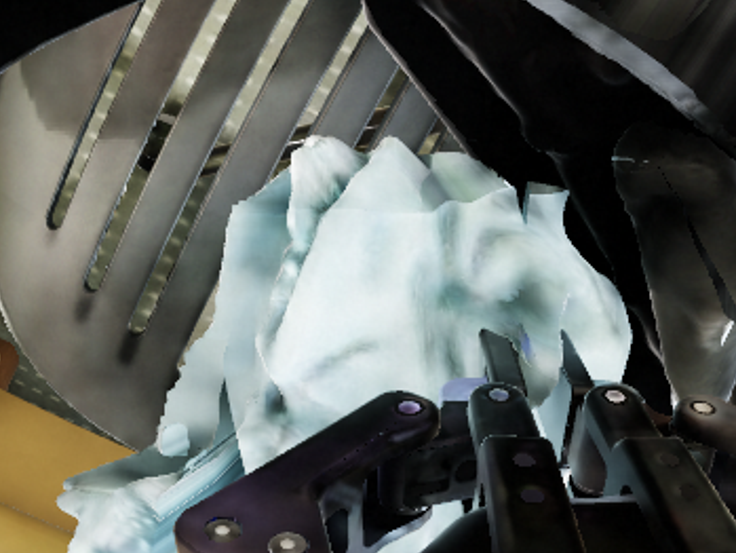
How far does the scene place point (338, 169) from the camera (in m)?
0.192

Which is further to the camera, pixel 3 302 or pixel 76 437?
pixel 76 437

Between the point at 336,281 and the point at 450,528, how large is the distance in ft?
0.296

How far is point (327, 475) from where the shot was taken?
0.099 m

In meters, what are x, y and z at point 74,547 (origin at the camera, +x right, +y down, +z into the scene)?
(-0.095, 0.086, 0.177)

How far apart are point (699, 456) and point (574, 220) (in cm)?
13.2

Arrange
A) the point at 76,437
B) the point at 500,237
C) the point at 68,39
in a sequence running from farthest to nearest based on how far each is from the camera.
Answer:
1. the point at 76,437
2. the point at 68,39
3. the point at 500,237

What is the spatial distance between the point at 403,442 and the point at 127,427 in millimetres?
190

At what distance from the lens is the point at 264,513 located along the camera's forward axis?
0.089 m

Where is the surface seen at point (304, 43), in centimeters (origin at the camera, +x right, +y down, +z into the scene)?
(-2.5, -9.1, 23.9)

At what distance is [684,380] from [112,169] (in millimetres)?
223

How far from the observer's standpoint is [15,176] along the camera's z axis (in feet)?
0.770

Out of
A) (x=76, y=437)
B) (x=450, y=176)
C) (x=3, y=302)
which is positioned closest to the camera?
(x=450, y=176)

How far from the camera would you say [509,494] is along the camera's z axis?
0.287ft

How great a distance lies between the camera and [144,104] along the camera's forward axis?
23.1 cm

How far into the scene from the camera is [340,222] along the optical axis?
169 mm

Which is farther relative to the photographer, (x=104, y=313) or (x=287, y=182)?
(x=104, y=313)

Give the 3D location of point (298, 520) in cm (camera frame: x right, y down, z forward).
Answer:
(-1.0, 3.6, 8.8)

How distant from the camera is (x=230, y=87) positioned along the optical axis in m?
0.237

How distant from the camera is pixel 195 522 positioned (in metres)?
0.086

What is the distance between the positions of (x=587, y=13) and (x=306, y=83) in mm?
133

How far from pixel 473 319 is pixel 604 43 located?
0.080m

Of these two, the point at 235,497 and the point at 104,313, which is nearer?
the point at 235,497
